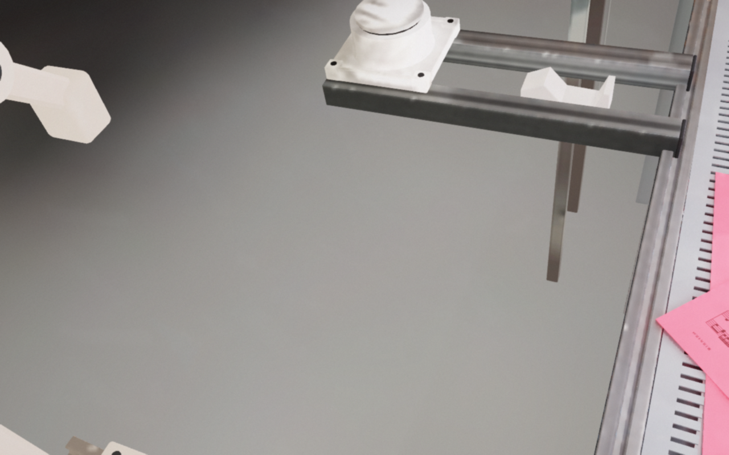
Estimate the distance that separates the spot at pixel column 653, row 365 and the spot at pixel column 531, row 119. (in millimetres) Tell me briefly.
Roughly 301mm in a straight line.
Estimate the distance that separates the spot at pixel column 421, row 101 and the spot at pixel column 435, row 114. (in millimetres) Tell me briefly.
Roughly 23mm in a straight line.
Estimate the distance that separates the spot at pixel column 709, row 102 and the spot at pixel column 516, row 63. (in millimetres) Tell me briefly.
Roughly 216mm in a straight line.
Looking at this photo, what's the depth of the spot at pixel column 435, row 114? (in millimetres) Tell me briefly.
Around 802mm.
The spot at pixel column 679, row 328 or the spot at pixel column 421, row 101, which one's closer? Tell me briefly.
The spot at pixel column 679, row 328, by the look of it.
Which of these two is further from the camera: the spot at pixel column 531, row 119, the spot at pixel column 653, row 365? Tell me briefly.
The spot at pixel column 531, row 119 is farther.
